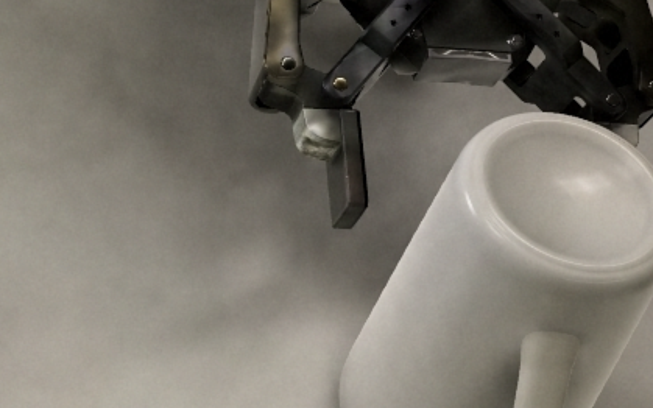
(1) The surface at (229, 405) vs the white cup at (525, 190), which is nearer the lens?
Solution: white cup at (525, 190)
(2) The surface at (399, 344) vs the surface at (181, 89), which is nearer the lens?
Solution: surface at (399, 344)
(3) The surface at (577, 324) vs the surface at (426, 67), which is nearer the lens?
Solution: surface at (577, 324)
(4) The surface at (212, 153) vs the surface at (596, 330), which is nearer the lens?
Solution: surface at (596, 330)
(5) Please compute the straight-line distance between the surface at (181, 89) and the surface at (229, 405). (Unit: centimetres) Leave out the unit.
Solution: 15.6
(6) Straight-line distance, the surface at (596, 330) to the white cup at (525, 190) (centimetres)? Leave out the unit.
Solution: 4.6
